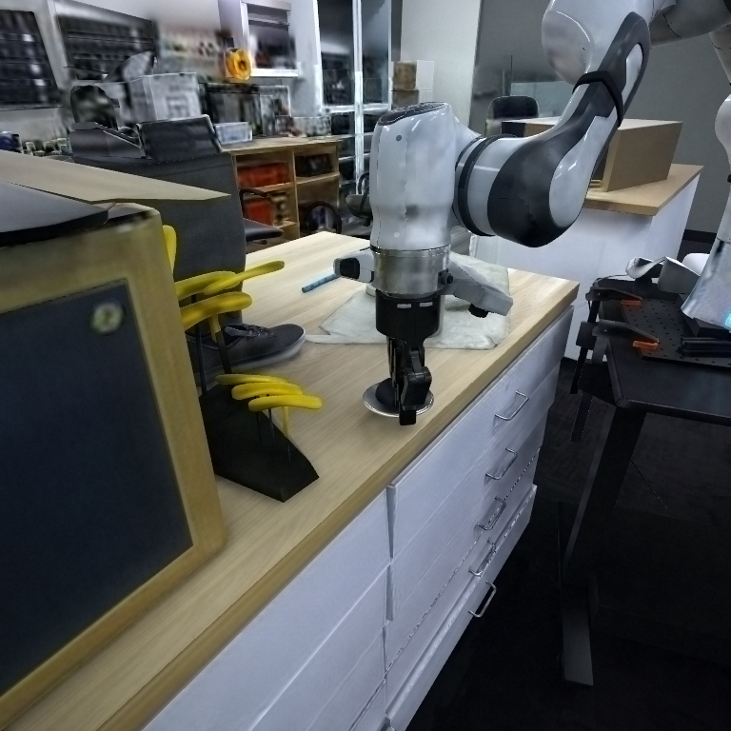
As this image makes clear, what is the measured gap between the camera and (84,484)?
0.34 metres

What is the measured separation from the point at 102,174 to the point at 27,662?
1.273 feet

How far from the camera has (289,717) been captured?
1.932ft

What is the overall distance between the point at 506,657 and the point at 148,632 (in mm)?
1122

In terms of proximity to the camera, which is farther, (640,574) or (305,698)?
(640,574)

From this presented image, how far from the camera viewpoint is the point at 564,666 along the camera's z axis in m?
1.12

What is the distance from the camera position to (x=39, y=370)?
0.30 meters

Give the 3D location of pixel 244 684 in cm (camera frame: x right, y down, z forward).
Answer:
(-12.1, 31.9, 48.7)

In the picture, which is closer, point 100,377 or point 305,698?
point 100,377

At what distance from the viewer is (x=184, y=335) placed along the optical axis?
1.239 feet

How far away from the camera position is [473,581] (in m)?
1.16

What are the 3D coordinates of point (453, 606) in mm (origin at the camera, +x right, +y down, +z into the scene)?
(198, 542, 1095)

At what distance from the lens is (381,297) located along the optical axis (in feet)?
1.77

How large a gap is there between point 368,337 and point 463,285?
38.2cm

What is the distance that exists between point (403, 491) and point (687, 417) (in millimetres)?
457

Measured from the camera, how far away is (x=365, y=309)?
39.77 inches

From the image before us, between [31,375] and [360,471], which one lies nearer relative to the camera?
[31,375]
